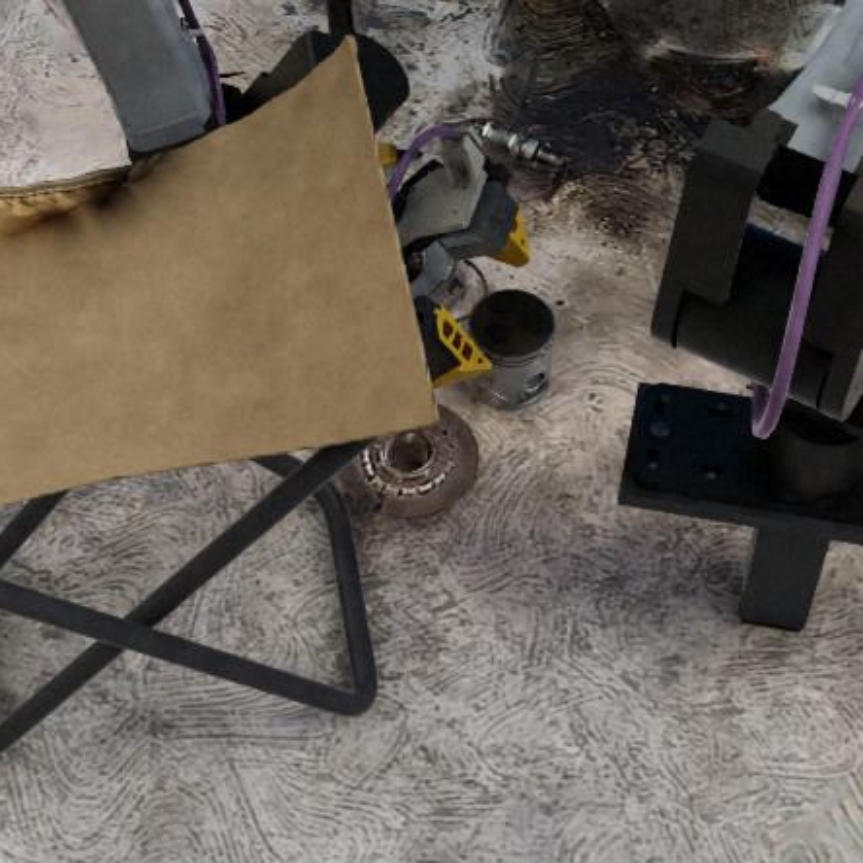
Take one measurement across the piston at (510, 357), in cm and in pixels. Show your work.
True size ≈ 8.2 cm
Edge pixels: (509, 411), (513, 289)
Apparent size = √((513 − 509)² + (411 − 289)²) = 122 px
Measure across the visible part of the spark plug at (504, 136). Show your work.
True size ≈ 7.8 cm
Edge pixels: (472, 119), (563, 168)
Apparent size = √((563 − 472)² + (168 − 119)²) = 103 px
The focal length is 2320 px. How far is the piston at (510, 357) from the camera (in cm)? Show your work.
Distance = focal length × true size ÷ apparent size = 2320 × 8.2 ÷ 122 = 155.9 cm
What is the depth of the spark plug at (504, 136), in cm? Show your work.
Distance = focal length × true size ÷ apparent size = 2320 × 7.8 ÷ 103 = 175.7 cm
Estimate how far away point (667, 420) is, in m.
1.346
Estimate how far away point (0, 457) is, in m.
1.217
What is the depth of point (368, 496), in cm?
149.4
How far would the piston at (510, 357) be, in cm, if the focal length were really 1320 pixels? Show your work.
Distance = focal length × true size ÷ apparent size = 1320 × 8.2 ÷ 122 = 88.7 cm
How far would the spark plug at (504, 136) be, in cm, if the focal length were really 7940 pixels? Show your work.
Distance = focal length × true size ÷ apparent size = 7940 × 7.8 ÷ 103 = 601.3 cm
